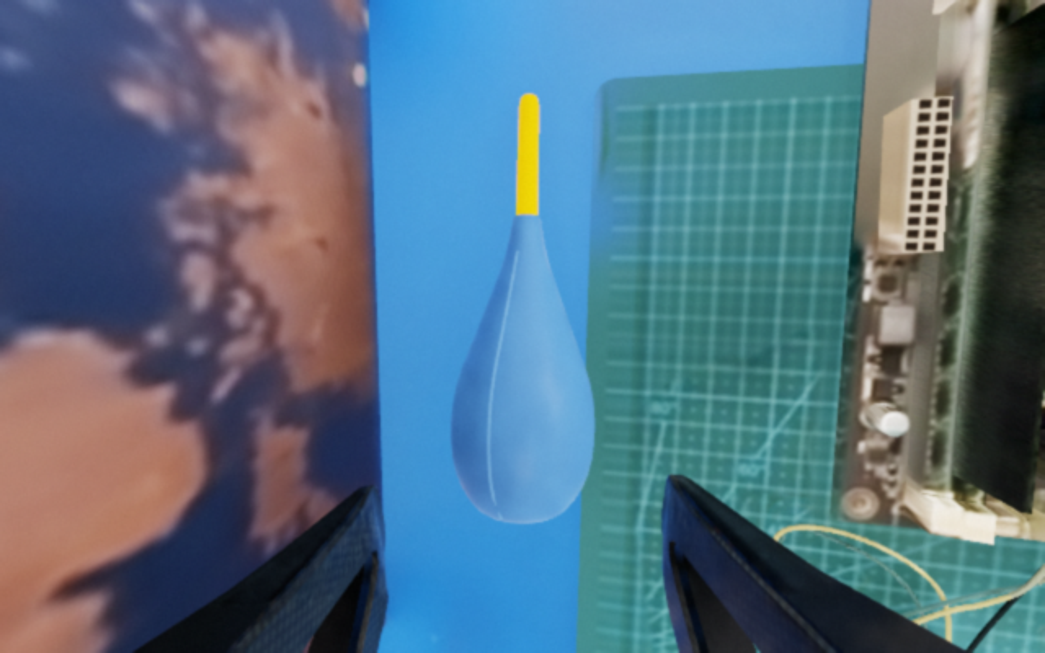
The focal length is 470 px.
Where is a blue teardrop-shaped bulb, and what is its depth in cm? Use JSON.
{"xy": [508, 430], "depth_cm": 12.9}
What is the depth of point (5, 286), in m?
0.064
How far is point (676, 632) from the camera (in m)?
0.084
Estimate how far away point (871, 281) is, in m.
0.140
